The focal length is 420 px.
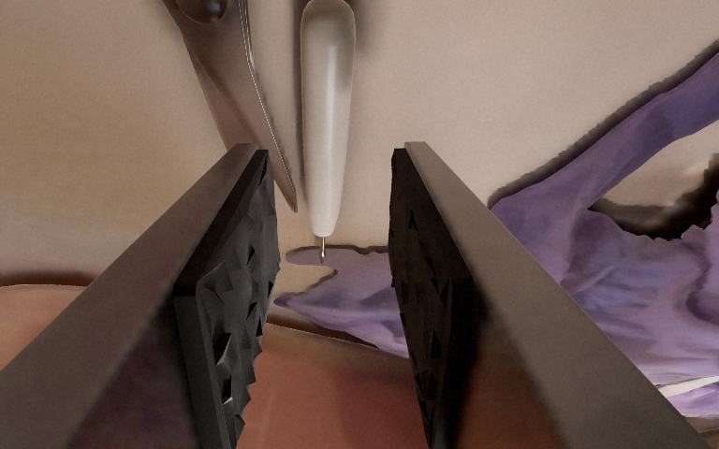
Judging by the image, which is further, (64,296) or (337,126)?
(64,296)

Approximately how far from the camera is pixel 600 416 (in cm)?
2.4

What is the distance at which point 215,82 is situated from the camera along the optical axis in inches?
3.51

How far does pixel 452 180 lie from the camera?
5.8cm

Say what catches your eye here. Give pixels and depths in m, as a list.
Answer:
- white handled seam ripper (327, 52): 0.080 m

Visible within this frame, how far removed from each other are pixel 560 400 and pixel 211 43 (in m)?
0.08

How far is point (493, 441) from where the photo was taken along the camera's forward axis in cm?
3.3

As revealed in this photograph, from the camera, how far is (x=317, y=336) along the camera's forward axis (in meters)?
0.19

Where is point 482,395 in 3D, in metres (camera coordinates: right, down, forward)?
(0.010, 0.014, 0.036)

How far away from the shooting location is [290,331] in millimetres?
182

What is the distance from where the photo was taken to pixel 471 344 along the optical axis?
0.126 feet

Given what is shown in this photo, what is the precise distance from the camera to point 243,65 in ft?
0.28

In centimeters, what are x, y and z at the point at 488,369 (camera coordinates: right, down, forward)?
(1.0, 1.2, 3.4)

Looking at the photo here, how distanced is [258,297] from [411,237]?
0.03 metres

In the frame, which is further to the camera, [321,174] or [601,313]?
[601,313]

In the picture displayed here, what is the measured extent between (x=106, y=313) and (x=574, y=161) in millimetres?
117

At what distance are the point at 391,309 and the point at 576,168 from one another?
0.299 ft

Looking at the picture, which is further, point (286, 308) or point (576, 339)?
point (286, 308)
